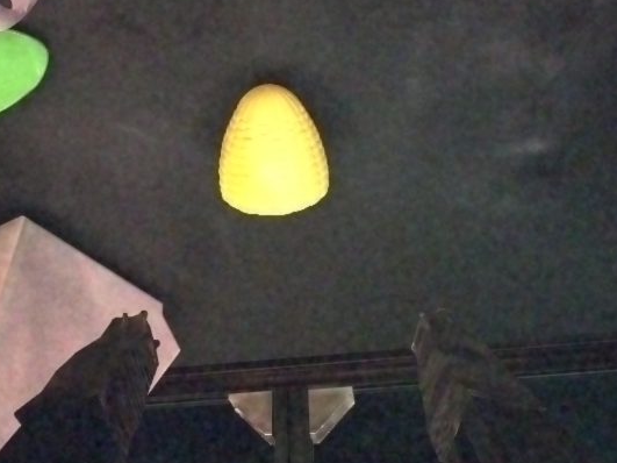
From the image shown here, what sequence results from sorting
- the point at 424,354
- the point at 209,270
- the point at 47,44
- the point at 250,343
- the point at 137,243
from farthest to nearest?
the point at 250,343, the point at 209,270, the point at 137,243, the point at 47,44, the point at 424,354

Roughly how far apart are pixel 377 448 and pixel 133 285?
0.177 metres

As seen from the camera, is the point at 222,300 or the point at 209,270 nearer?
the point at 209,270

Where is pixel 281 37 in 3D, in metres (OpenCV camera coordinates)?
(-0.009, -0.062, 0.205)

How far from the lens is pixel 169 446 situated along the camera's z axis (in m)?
0.396

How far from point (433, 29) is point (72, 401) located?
6.09 inches

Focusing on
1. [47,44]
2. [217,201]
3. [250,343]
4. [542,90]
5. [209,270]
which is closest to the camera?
[47,44]

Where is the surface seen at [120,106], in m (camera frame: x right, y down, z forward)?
(-0.067, -0.044, 0.225)

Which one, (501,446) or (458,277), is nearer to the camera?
(501,446)

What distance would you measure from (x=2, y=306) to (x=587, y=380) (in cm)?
33.0

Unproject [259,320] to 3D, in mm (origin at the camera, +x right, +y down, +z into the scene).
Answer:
(-27, 49, 354)

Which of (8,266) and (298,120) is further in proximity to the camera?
(8,266)

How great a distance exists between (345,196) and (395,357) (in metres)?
0.151

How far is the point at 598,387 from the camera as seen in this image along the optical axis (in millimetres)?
390

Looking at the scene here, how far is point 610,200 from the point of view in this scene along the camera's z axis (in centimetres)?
27.9

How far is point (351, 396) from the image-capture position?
0.386 metres

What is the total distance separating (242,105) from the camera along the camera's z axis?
208 millimetres

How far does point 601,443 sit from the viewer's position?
0.367 meters

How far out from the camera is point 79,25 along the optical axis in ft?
0.647

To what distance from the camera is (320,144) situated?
21.7cm

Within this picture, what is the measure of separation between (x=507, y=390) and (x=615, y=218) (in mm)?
202

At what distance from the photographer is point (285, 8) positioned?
196 millimetres
